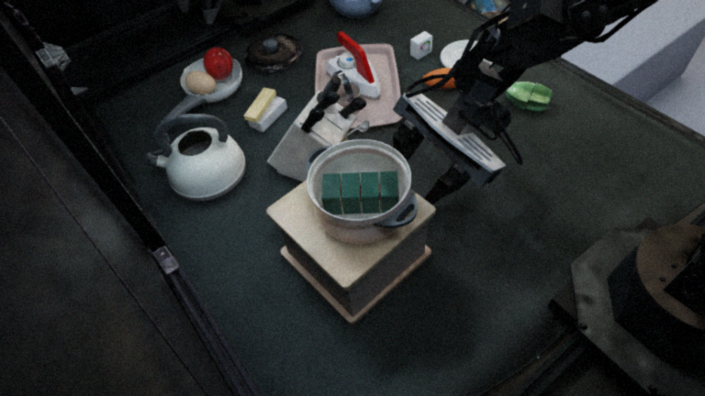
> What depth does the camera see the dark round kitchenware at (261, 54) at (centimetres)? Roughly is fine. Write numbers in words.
Ninety-three centimetres.
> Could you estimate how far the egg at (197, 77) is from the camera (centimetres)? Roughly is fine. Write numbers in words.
Eighty-six centimetres.
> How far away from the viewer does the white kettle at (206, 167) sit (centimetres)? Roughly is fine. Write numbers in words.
Seventy-one centimetres.
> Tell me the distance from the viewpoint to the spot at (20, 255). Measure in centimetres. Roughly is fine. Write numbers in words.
Nineteen centimetres.
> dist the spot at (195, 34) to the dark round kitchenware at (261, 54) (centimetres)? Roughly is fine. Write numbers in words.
Nineteen centimetres.
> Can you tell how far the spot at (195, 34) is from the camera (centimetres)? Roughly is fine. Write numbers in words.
One hundred two centimetres.
